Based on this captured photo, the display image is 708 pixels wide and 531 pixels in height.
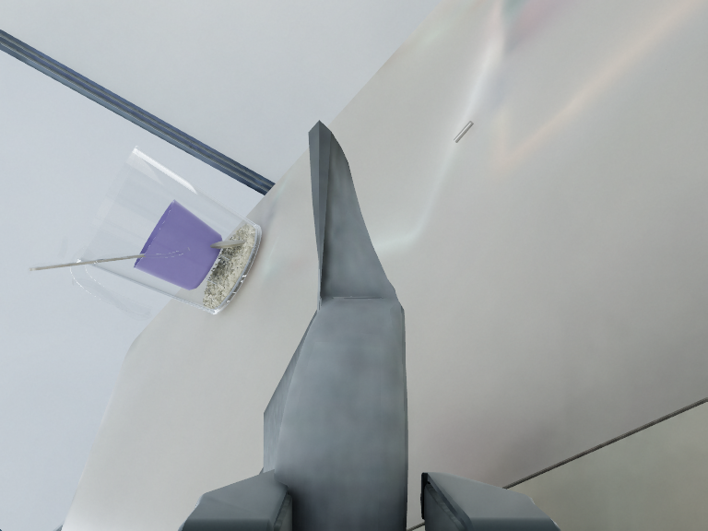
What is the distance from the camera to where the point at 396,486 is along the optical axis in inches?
3.43

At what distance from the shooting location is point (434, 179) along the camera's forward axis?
0.456 metres

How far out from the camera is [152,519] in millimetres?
605

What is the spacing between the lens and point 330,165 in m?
0.112

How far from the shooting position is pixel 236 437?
53.4 cm

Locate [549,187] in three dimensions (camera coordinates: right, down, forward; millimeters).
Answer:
(81, -32, 350)

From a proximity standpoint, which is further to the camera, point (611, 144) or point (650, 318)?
point (611, 144)

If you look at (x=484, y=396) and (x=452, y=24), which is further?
(x=452, y=24)

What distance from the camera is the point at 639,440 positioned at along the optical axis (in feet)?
0.803

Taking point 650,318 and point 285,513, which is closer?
point 285,513

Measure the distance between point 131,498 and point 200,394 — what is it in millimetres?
111

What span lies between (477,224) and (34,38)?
25.66 inches

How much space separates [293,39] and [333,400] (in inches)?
30.90

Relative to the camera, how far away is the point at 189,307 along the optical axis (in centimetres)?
81.1

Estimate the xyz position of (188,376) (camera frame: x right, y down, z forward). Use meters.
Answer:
(-0.136, 0.091, 0.699)

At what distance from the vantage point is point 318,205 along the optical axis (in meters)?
0.109

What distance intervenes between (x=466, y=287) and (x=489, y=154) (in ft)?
0.252
